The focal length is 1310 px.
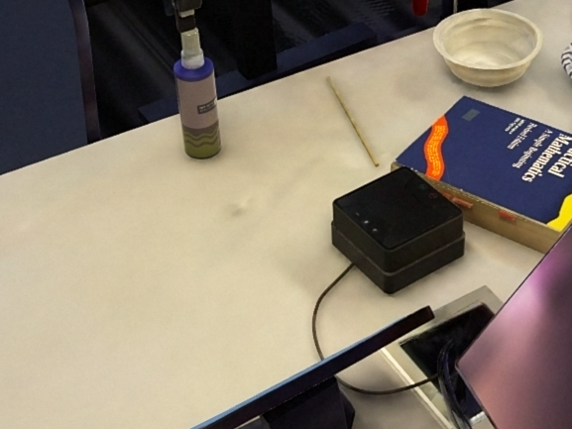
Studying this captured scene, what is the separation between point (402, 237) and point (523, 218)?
0.16 m

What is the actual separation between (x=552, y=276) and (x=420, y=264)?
255 millimetres

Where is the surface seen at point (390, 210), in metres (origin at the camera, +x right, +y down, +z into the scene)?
(0.123, -0.005, 1.549)

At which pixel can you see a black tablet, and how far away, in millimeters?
[311, 404], 1297 millimeters

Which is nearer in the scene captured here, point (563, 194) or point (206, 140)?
point (563, 194)

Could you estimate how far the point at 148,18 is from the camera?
11.214ft

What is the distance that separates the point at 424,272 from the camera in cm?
155.1

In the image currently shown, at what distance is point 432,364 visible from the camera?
145.7cm

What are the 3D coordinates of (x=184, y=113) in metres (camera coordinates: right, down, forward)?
(-0.131, -0.132, 1.709)

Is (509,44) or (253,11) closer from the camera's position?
(509,44)

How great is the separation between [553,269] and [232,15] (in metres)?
1.77

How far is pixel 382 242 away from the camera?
1.51 m

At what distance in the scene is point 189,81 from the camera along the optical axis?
166.9 centimetres

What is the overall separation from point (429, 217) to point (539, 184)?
6.48 inches

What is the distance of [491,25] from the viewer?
1.89 metres

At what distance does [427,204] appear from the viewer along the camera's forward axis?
61.09 inches

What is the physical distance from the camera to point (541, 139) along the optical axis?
65.86 inches

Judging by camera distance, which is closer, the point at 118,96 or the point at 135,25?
the point at 118,96
